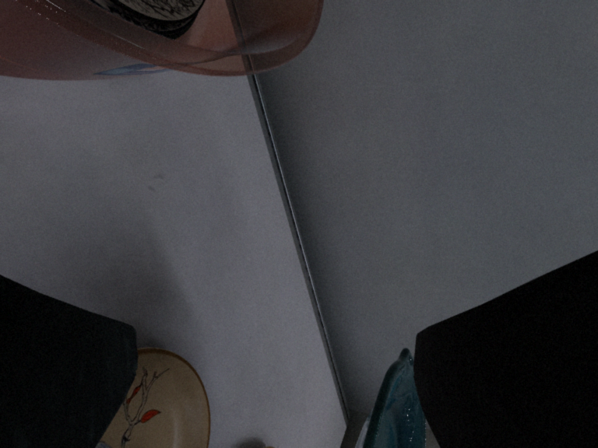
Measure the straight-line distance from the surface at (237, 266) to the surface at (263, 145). I'd say 7.7 inches.
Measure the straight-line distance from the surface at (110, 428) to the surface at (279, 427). I'd say 13.3 inches.
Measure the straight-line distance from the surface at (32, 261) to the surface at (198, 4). I'd say 11.5 inches.
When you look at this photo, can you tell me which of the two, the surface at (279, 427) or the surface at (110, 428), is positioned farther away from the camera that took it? My answer is the surface at (279, 427).
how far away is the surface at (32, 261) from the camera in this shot It's 10.2 inches away.
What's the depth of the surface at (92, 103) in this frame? Depth: 11.8 inches.
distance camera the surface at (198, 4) Somewhere near 13.9 inches.
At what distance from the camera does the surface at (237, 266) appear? Close to 18.8 inches.
